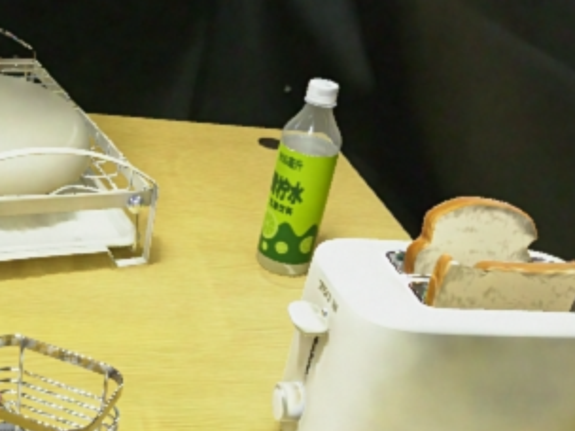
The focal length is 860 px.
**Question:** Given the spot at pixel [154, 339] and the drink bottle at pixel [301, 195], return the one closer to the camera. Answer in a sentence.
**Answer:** Of the spot at pixel [154, 339] and the drink bottle at pixel [301, 195], the lower depth value goes to the spot at pixel [154, 339].

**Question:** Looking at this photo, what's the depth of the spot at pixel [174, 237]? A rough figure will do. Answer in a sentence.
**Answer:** The spot at pixel [174, 237] is at a depth of 39 in.

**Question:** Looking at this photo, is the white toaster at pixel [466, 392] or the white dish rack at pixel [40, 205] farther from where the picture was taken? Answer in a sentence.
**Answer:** Of the white toaster at pixel [466, 392] and the white dish rack at pixel [40, 205], the more remote from the camera is the white dish rack.

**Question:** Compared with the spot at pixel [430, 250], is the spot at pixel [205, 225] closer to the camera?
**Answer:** no

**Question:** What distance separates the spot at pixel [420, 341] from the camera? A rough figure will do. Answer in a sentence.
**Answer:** The camera is separated from the spot at pixel [420, 341] by 23 in.

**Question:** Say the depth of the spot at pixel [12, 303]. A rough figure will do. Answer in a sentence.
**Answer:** Looking through the camera, the spot at pixel [12, 303] is about 31 in away.

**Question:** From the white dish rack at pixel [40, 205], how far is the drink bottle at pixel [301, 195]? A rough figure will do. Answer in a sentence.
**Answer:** The real-world distance between the white dish rack at pixel [40, 205] and the drink bottle at pixel [301, 195] is approximately 11 in.

